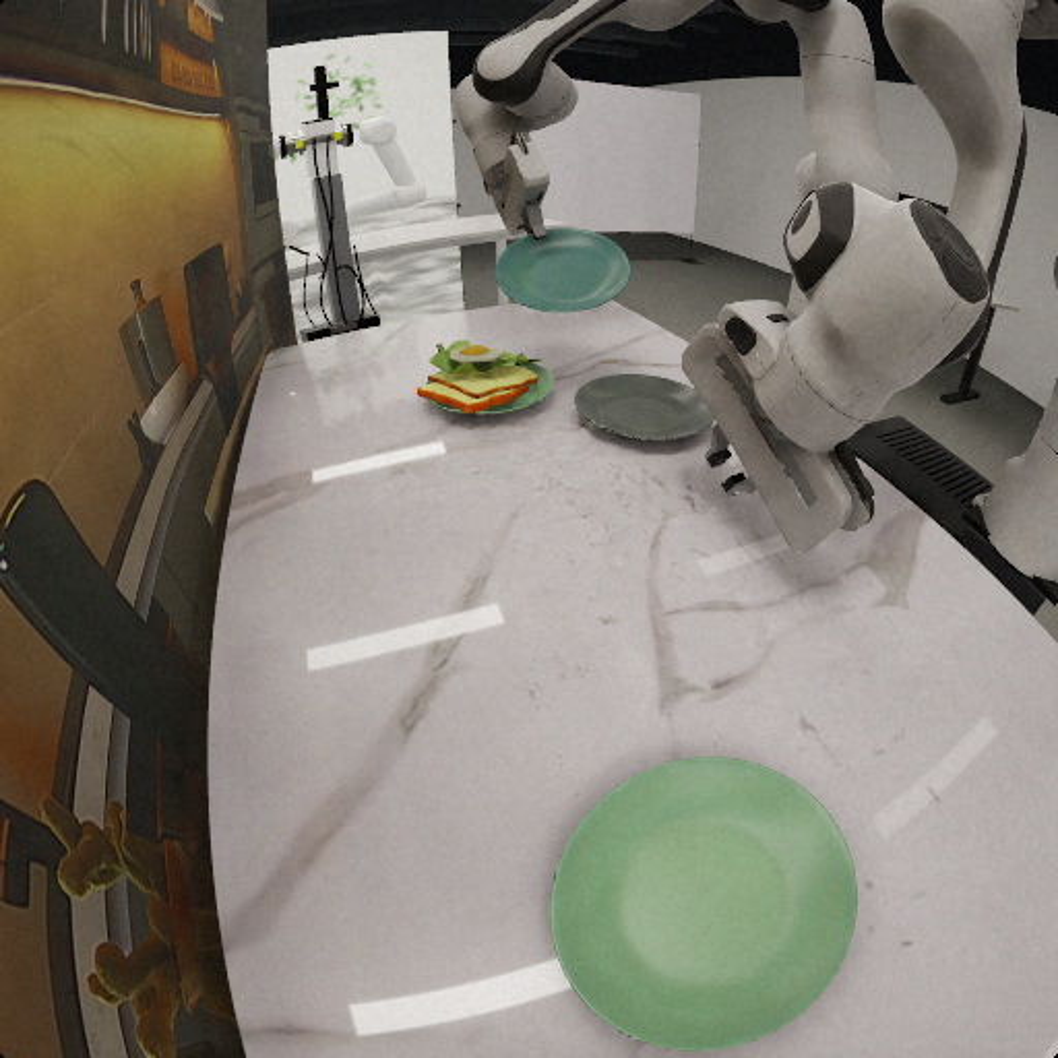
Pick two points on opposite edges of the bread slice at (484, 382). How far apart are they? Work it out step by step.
True size ≈ 12.3 cm
Opposite edges: (448, 386), (539, 377)
Size in pixels = √((539 − 448)² + (386 − 377)²) = 91 px
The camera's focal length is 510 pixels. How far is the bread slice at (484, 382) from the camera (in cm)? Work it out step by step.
Distance = focal length × true size / size in pixels = 510 × 12.3 / 91 = 68.9 cm
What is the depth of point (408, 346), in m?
0.869
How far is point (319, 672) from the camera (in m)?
0.359
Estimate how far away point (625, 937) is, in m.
0.214
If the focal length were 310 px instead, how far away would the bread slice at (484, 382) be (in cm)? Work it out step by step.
Distance = focal length × true size / size in pixels = 310 × 12.3 / 91 = 41.9 cm
